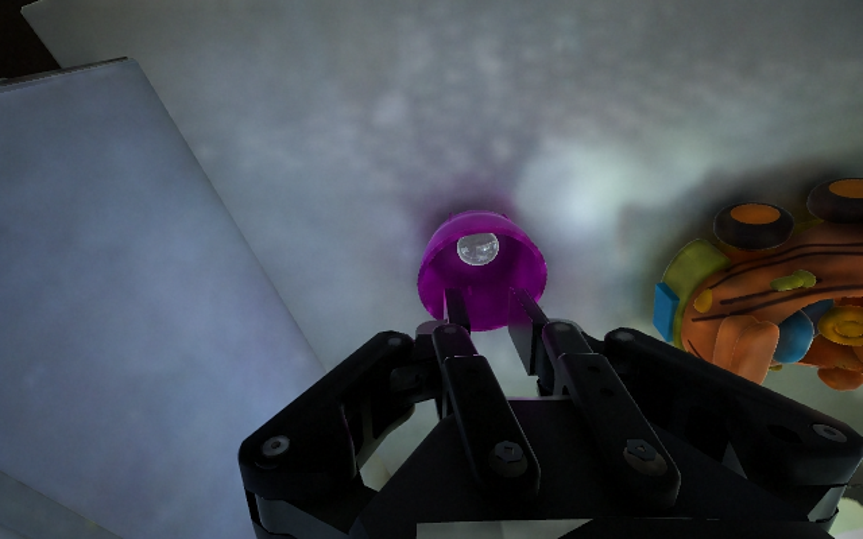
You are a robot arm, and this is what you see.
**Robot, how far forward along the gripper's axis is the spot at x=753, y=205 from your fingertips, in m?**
0.024 m.

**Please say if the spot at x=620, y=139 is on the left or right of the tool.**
Looks like right.

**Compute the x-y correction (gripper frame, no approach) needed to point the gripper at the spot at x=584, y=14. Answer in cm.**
Shift 3.5 cm right and 11.8 cm up.

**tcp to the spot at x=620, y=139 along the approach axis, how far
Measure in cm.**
Roughly 2.5 cm ahead of the tips.

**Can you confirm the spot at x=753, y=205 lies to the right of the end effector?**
yes

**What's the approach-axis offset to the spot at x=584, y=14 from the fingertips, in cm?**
1.2 cm or so.

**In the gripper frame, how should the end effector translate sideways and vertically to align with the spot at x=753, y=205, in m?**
You'd move 0.133 m right and 0.042 m up.

